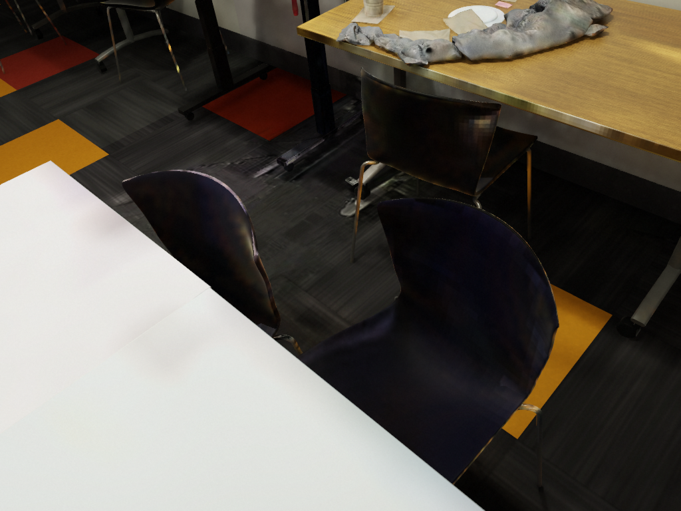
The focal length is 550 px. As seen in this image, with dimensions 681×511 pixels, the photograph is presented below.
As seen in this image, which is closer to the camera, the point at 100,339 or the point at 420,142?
the point at 100,339

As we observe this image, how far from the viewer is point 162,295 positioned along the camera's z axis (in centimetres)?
114.8

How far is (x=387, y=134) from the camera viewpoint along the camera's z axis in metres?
1.73

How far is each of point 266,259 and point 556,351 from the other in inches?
45.14

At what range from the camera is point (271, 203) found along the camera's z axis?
2.51 meters

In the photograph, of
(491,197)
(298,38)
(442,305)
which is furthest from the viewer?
(298,38)

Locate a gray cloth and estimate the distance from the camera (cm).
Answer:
(552,27), 165.3 cm

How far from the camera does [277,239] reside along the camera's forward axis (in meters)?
2.34

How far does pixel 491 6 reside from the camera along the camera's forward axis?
191.2cm

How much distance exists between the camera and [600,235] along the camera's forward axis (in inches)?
86.13

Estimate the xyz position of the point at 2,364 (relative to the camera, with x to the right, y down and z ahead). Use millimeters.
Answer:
(-644, 209, 1050)

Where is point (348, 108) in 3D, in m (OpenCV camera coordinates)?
(0.046, -0.814, 3.057)

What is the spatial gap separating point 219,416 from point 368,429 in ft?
0.83

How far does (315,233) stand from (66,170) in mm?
1453

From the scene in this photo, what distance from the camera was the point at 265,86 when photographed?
10.932 ft

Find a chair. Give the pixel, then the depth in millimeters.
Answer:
(470, 146), 1569 millimeters

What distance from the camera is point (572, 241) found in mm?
2177

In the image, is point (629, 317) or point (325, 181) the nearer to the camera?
point (629, 317)

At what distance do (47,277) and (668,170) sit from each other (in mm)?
2132
